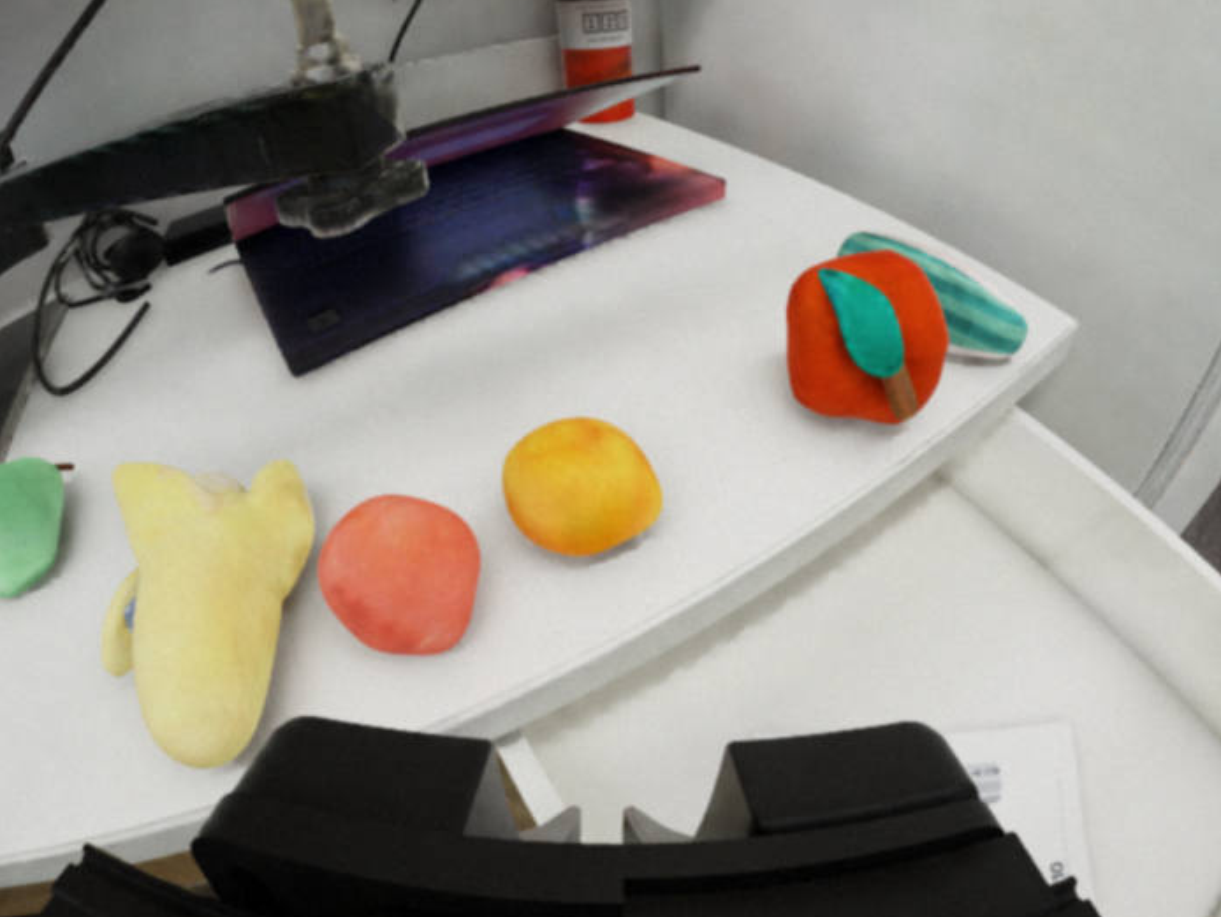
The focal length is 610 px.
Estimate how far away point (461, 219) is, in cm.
42.8
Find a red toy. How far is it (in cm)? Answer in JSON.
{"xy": [409, 601], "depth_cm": 17.2}
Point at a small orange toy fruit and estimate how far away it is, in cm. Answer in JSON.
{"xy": [618, 495], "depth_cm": 20.4}
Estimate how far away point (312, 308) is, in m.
0.347
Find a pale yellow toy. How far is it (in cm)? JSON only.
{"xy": [203, 634], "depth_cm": 14.7}
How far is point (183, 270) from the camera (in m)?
0.467
